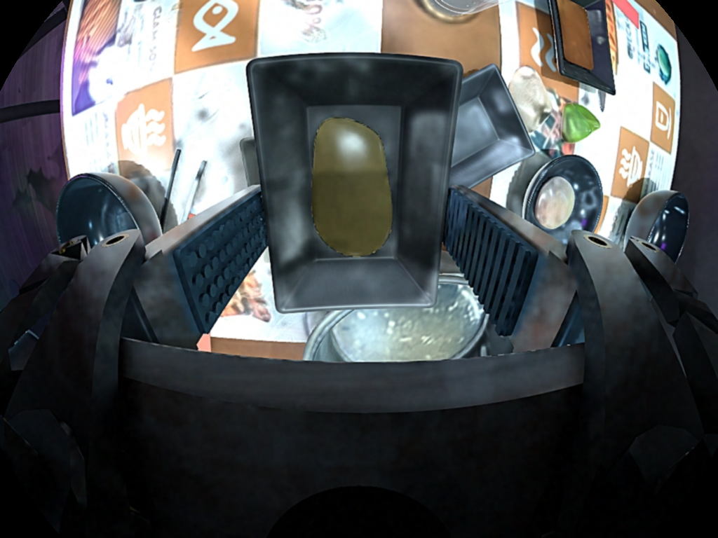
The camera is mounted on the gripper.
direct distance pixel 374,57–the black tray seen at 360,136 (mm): 30
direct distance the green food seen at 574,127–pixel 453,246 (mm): 174
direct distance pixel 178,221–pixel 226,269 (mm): 171
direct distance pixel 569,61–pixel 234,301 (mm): 346
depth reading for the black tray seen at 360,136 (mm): 90
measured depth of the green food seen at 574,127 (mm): 146
